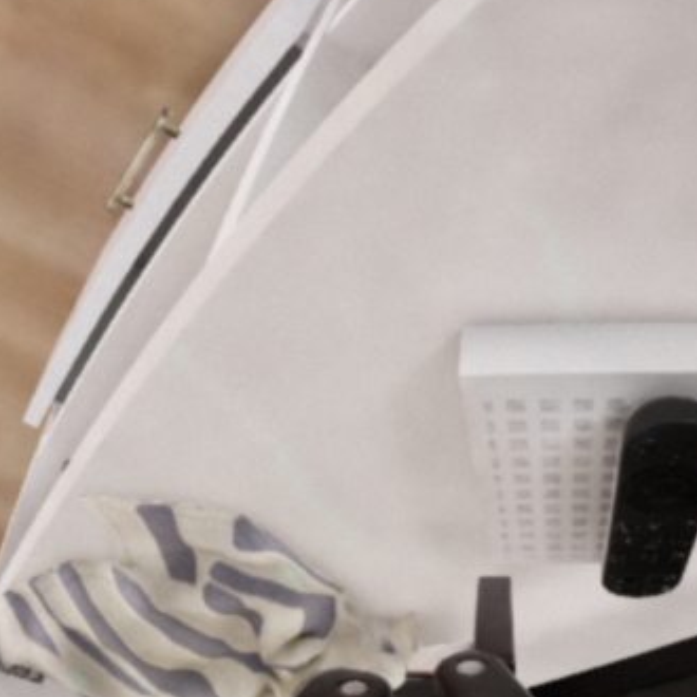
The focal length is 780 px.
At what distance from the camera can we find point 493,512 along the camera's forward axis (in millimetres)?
287

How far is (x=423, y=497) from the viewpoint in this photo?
0.326 meters

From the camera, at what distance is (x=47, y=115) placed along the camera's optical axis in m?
0.901

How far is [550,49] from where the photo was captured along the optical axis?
17.2 cm

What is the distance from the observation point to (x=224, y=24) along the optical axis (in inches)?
31.17

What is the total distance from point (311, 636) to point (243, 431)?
0.163m

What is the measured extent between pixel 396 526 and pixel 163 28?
67.0 cm

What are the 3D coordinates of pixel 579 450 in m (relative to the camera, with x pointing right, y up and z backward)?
(0.077, -0.033, -0.250)

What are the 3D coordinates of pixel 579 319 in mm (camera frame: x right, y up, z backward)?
(71, 10, -235)

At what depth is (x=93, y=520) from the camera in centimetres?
38.4

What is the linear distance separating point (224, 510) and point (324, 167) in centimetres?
19.9

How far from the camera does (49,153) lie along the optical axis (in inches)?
37.19

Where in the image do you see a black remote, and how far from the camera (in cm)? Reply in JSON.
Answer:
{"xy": [674, 438], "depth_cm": 21.4}

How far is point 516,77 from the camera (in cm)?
17.9

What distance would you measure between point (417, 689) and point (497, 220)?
136 millimetres
